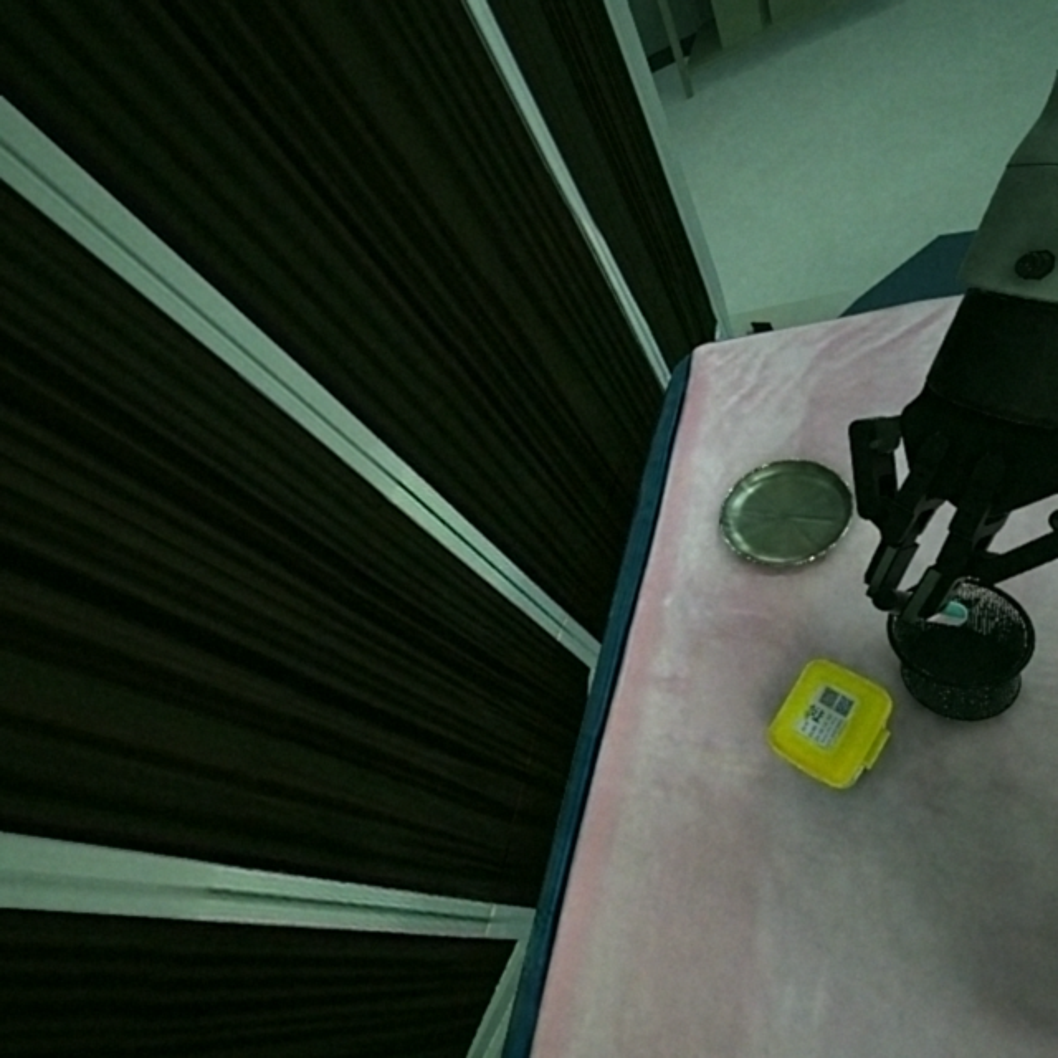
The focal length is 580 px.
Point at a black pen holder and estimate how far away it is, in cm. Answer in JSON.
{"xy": [979, 671], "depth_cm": 49.3}
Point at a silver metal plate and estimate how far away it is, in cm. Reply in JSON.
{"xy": [799, 491], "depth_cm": 66.5}
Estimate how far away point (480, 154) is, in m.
0.740
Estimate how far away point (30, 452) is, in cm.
50.0
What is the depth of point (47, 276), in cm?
53.7
